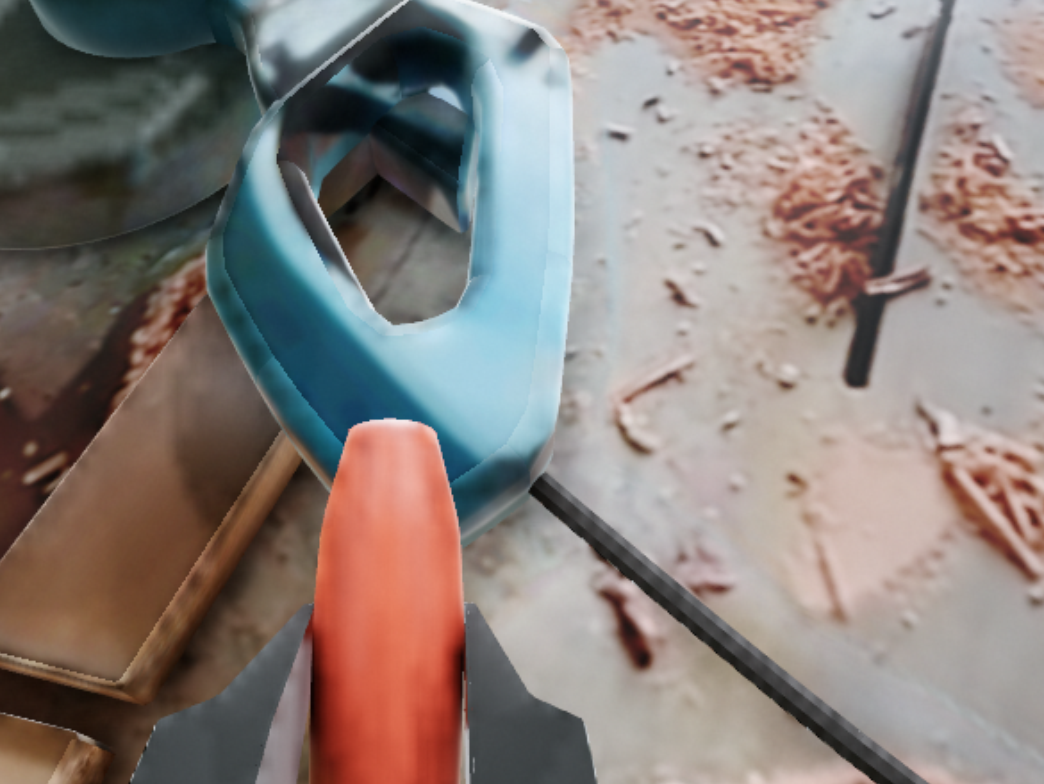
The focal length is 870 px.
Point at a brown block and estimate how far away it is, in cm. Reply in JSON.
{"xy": [74, 615], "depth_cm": 21.4}
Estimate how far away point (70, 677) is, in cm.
20.8
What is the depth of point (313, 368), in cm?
21.4
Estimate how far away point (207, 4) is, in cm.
30.1
